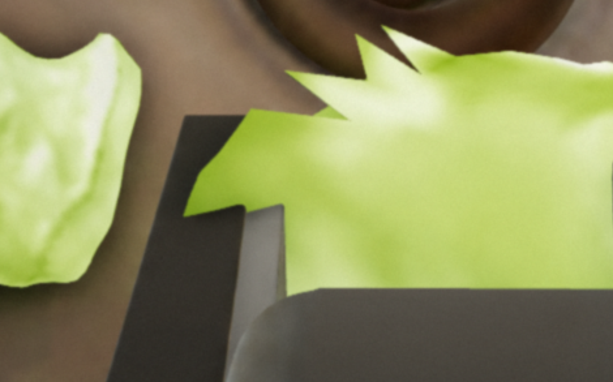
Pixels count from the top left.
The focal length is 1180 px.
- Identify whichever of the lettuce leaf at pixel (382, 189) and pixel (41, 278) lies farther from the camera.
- Pixel (41, 278).
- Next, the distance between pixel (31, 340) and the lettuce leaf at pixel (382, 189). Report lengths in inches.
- About 5.8 in.
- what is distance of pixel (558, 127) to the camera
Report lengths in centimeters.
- About 10.1 cm.
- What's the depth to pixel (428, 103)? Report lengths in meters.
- About 0.102 m.
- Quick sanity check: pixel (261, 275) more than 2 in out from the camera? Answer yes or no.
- Yes.
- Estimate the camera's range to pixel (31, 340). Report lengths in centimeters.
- About 23.0 cm.
